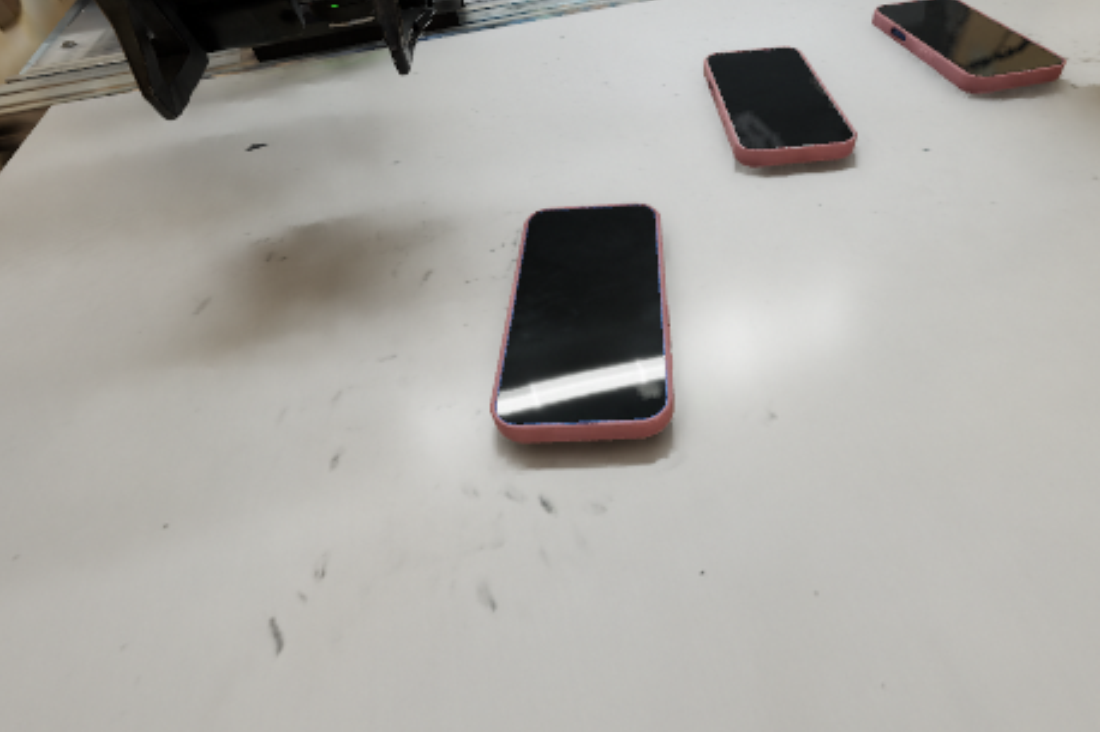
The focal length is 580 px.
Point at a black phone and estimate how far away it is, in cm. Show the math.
Position in the image: (565, 322)
Edges: (511, 319), (662, 311)
Size in the image = sqrt((662 - 511)^2 + (319 - 311)^2) = 151 px
Physical size ≈ 6.9 cm
Depth = focal length * physical size / size in the image = 580 * 6.9 / 151 = 26.5 cm
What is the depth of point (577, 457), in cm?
23.2
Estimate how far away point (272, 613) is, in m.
0.199
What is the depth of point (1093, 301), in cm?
26.9
